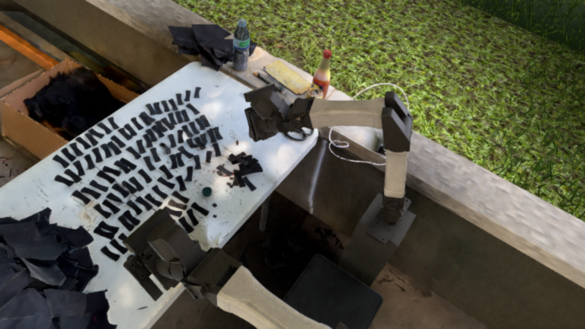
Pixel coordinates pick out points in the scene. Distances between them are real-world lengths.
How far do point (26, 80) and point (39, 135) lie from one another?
2.092 feet

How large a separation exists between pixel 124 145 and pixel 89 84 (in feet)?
3.377

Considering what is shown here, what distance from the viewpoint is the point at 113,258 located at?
112.8 centimetres

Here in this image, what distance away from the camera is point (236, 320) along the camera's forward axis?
164.3 centimetres

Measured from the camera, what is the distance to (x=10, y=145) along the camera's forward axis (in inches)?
78.99

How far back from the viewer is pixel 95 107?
6.844 feet

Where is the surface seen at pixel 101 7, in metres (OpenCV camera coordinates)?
(-0.861, -0.707, 1.876)

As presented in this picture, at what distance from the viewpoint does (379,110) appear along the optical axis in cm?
97.8

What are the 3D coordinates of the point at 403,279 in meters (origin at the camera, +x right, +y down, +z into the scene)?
(0.501, 0.518, 1.877)

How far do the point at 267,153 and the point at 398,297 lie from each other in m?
0.915

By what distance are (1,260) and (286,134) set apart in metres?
0.889

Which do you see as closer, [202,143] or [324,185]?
[202,143]

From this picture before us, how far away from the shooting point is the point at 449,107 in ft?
9.376

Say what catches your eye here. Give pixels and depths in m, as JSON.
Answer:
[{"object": "black scraps", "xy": [202, 33], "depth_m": 1.739}, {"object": "yellowed board", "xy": [298, 85], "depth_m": 1.634}, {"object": "cardboard box", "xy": [38, 145], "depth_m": 1.909}]

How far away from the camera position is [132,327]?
3.361ft

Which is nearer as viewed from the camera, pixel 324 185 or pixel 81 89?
pixel 324 185

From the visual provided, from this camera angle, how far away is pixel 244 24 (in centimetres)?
151.0

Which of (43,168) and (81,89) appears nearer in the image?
(43,168)
